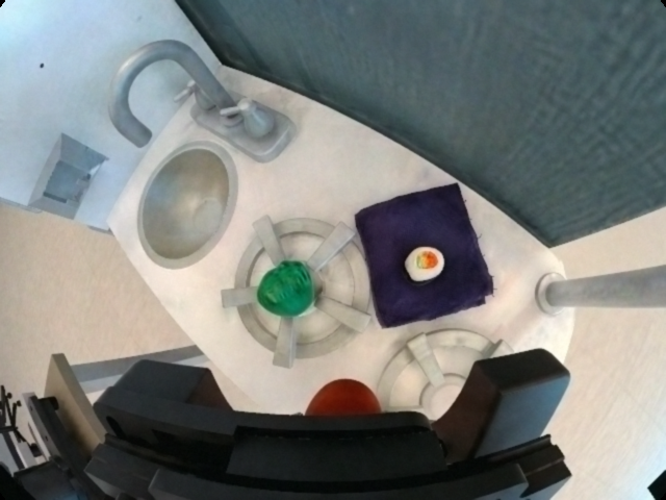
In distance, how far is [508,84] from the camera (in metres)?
0.118

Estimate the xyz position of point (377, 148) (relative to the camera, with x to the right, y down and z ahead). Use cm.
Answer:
(4.4, -10.1, 26.9)

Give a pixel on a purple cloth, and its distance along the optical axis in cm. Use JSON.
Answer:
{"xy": [465, 286], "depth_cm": 22.8}

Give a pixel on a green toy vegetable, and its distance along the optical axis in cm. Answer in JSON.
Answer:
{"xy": [286, 278], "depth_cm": 20.8}

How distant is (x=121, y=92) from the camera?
6.16 inches

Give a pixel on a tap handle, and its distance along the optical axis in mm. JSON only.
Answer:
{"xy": [255, 124], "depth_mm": 257}

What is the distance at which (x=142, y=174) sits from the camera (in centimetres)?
32.8

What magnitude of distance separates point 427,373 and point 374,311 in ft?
0.234

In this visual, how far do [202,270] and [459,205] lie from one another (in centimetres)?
26.7

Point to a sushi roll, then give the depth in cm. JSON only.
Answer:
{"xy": [430, 268], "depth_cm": 20.8}

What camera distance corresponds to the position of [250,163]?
11.54 inches

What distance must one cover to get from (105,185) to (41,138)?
5.05 inches

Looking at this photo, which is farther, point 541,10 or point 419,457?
point 541,10

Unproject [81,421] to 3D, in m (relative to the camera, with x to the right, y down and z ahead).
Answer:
(-0.265, 0.180, 0.175)

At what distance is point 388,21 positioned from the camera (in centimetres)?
13.4

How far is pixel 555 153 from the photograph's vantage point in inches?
5.19

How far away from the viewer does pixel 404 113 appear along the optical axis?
227 millimetres

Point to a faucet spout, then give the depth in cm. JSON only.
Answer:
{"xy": [117, 115], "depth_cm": 16.7}

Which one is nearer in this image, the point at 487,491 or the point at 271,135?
the point at 487,491

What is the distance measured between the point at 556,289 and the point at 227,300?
29.7 centimetres

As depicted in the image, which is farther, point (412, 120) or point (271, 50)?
point (271, 50)

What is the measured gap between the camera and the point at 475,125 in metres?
0.174
